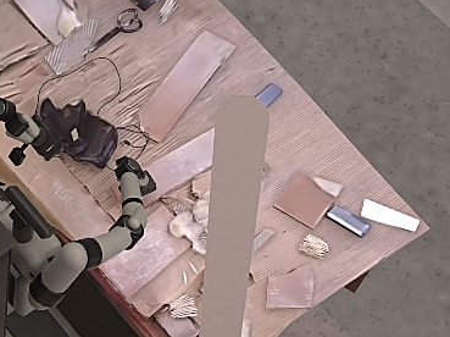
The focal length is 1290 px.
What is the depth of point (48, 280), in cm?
355.7
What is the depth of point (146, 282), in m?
4.121
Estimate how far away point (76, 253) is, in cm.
351.1
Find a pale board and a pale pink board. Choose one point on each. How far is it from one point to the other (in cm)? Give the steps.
Pale board: pixel (44, 1), depth ≈ 454.4 cm
Pale pink board: pixel (207, 51), depth ≈ 455.1 cm
Difference in the image plane ≈ 60.0 cm
Depth difference = 455.1 - 454.4 = 0.7 cm
Distance = √(difference in the image plane² + depth difference²) = √(60.0² + 0.7²) = 60.0 cm
